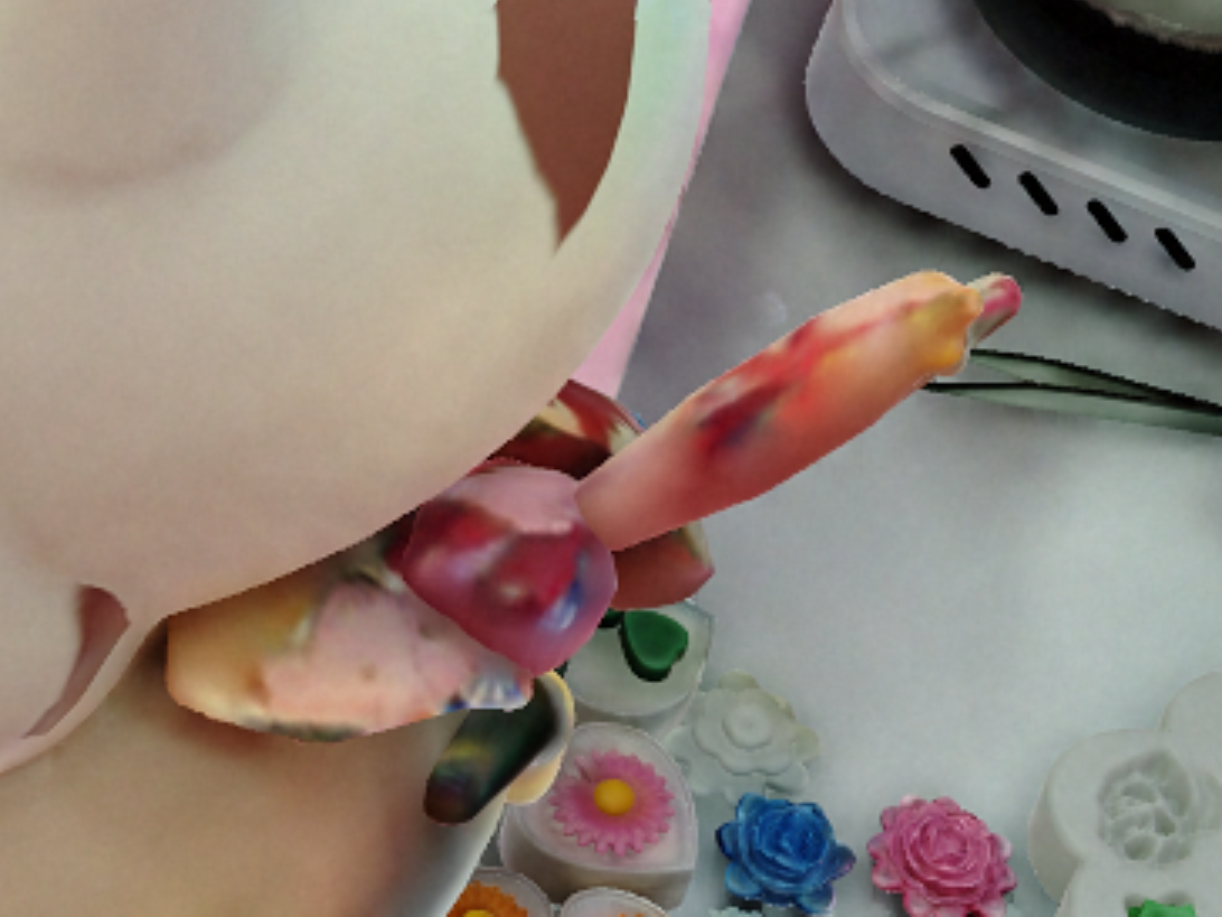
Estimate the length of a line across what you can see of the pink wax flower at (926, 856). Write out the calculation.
Actual size ~ 3.4 cm
Endpoints: (872, 856), (1010, 856)
Apparent size = 1010 - 872 = 138 px
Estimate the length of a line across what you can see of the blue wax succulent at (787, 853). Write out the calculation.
Actual size ~ 3.4 cm
Endpoints: (715, 835), (852, 869)
Apparent size = sqrt((852 - 715)**2 + (869 - 835)**2) = 141 px
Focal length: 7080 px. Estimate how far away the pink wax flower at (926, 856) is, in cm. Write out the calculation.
Distance = focal length * actual size / apparent size = 7080 * 3.4 / 138 = 174.4 cm
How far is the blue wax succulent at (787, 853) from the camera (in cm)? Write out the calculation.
Distance = focal length * actual size / apparent size = 7080 * 3.4 / 141 = 170.7 cm
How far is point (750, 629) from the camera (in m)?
1.726
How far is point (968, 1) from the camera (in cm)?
180.8
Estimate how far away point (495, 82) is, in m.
1.082
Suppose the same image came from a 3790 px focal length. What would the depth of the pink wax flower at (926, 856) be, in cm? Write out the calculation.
Distance = focal length * actual size / apparent size = 3790 * 3.4 / 138 = 93.4 cm
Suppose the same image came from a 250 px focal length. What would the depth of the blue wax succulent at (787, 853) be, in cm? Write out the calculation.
Distance = focal length * actual size / apparent size = 250 * 3.4 / 141 = 6.0 cm
